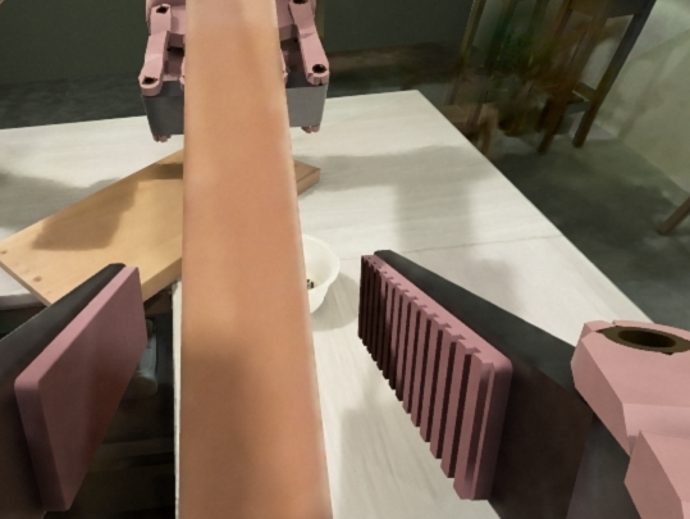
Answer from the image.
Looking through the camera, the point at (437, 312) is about 7.2 cm away.
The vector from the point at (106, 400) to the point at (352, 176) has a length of 59.9 cm.
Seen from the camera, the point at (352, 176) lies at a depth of 65.3 cm.
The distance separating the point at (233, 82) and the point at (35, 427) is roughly 7.0 cm.
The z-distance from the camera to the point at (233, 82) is 9.0 cm.
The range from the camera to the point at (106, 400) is 6.8 cm.
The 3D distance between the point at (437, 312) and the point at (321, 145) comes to 67.0 cm.
